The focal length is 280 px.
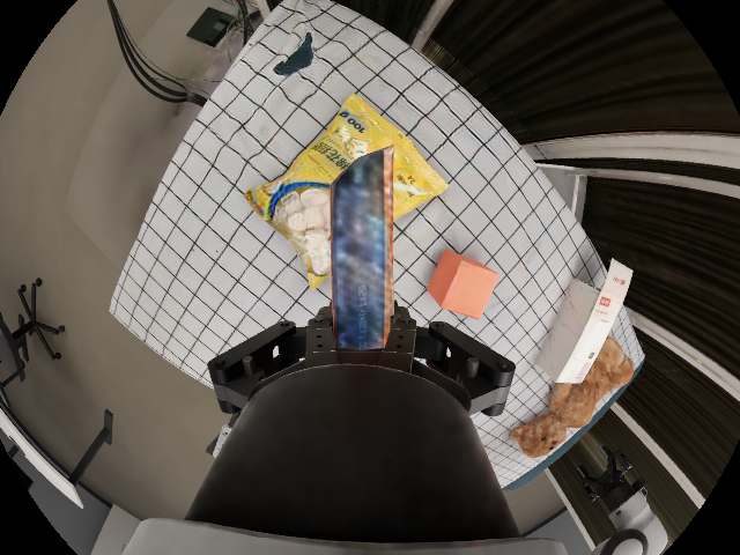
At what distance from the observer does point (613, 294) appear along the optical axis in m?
0.38

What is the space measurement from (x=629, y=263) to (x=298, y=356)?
115.2 centimetres

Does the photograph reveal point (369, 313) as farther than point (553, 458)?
No

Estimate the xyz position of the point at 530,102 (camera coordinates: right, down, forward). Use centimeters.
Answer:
(39.2, -42.9, 50.7)

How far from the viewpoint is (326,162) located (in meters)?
0.32

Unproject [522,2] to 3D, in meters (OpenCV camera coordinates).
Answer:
(0.299, -0.540, 0.292)

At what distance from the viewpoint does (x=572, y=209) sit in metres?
1.02

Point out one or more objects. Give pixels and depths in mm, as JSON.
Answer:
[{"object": "dark square panel", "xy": [211, 30], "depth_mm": 682}, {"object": "red-orange cube", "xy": [470, 285], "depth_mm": 365}, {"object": "brown teddy bear", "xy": [547, 429], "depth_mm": 513}]

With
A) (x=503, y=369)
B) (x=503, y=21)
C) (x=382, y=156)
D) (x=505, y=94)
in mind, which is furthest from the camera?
(x=505, y=94)

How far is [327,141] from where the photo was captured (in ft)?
1.04

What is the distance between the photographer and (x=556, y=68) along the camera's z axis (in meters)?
0.36

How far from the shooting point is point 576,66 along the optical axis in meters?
0.31

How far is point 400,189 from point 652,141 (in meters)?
0.47

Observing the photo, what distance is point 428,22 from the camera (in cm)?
55.9

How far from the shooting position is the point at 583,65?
0.29 meters

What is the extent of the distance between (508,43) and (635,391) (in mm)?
1285

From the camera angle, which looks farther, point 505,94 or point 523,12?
point 505,94

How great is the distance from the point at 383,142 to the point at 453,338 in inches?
11.32
